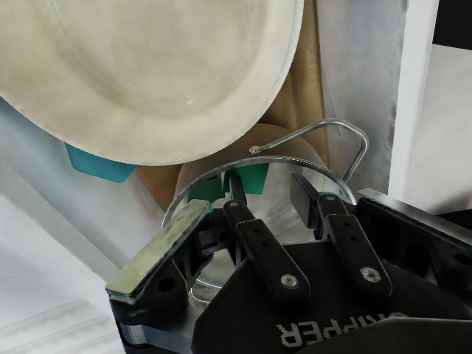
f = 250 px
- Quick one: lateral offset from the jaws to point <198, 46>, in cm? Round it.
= left: 4
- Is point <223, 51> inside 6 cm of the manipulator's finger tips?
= No.
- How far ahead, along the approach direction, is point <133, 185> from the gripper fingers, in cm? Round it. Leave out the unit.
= 3
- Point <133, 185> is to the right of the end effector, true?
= No.
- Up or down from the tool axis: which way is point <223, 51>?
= up
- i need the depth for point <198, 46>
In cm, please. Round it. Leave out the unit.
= 14
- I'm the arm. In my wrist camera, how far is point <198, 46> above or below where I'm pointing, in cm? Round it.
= up: 9
